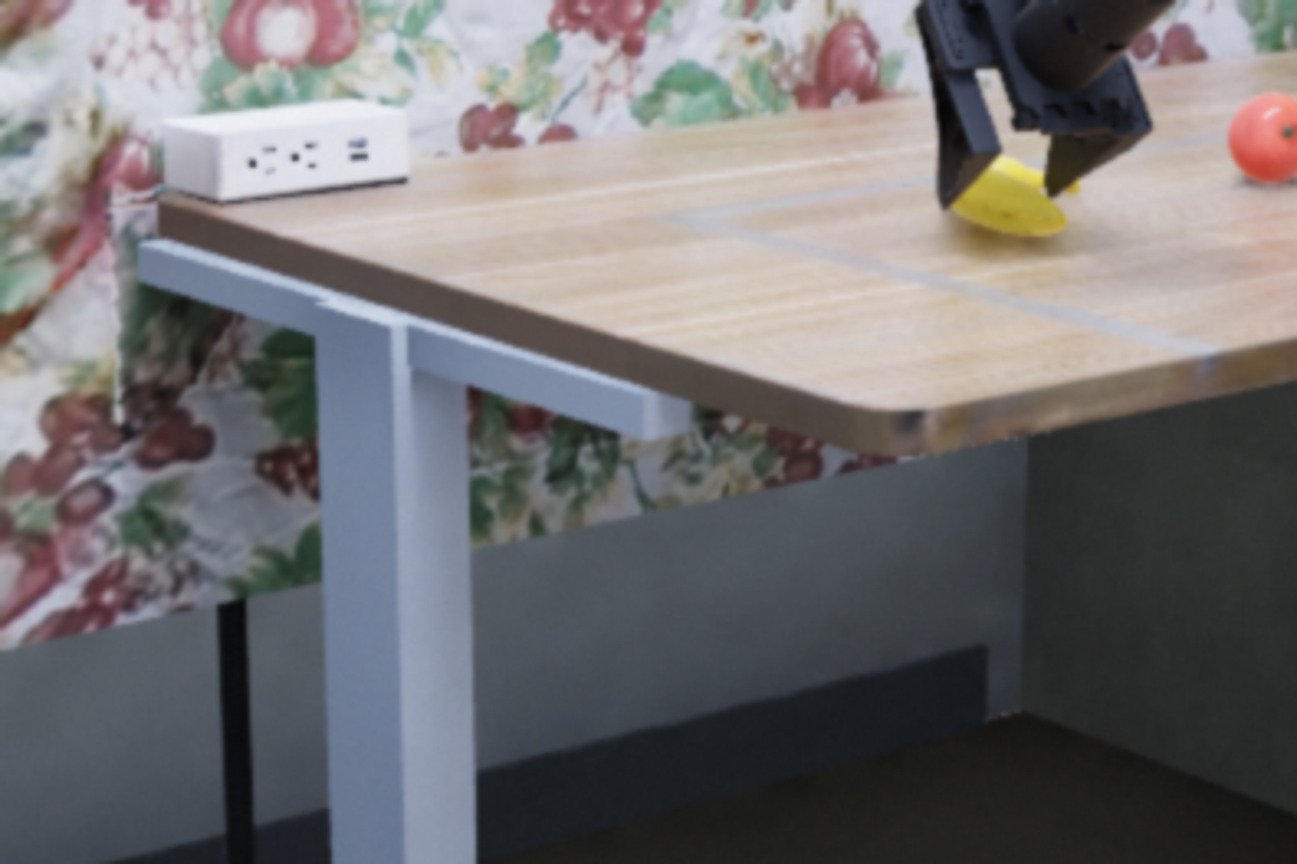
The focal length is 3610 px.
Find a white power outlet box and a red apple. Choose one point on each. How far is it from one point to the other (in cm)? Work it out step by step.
White power outlet box: pixel (372, 139), depth: about 228.9 cm
Red apple: pixel (1288, 142), depth: about 230.4 cm
Difference in the image plane: about 58.2 cm
Depth difference = 230.4 - 228.9 = 1.5 cm
Distance = sqrt(difference in the image plane^2 + depth difference^2) = sqrt(58.2^2 + 1.5^2) = 58.2 cm
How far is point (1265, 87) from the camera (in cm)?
273.2
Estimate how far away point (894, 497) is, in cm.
380.2
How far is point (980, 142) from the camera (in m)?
2.06
